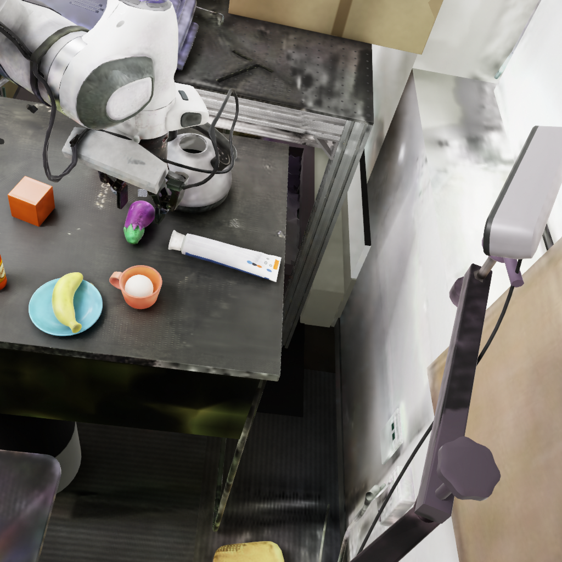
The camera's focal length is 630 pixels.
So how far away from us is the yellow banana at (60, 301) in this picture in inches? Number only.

33.7

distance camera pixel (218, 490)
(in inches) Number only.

59.6

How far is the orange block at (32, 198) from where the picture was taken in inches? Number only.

36.9

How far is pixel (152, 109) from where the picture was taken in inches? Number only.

31.4

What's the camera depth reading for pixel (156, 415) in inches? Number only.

39.7

